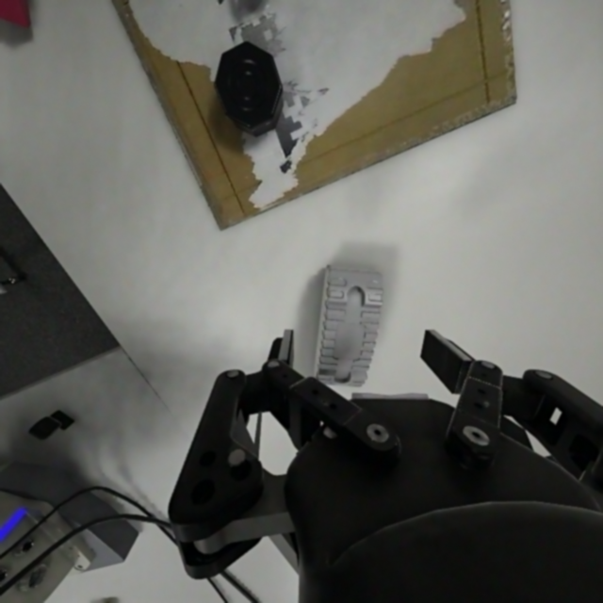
Q1. If I drew a straight line from the grey arched block at [358, 297] to the black octagonal container at [251, 93], how long would it be? Answer in mm.
A1. 190 millimetres

Q2. Is it more than 70 millimetres from the camera to the black octagonal container at [251, 93]? Yes or no?
A2. Yes

Q3. Need the closer of the spot at [203, 581] and the grey arched block at [358, 297] to the camera.
A3. The grey arched block at [358, 297]

